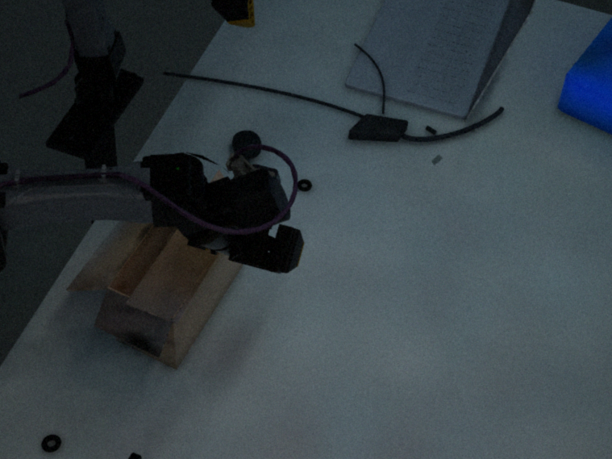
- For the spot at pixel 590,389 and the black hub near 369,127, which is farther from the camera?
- The black hub near 369,127.
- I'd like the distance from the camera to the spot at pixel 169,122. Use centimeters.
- 213cm.
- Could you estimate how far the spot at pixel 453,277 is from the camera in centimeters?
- 194cm.
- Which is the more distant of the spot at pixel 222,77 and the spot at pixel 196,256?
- The spot at pixel 222,77.
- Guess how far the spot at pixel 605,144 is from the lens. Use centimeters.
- 215cm.
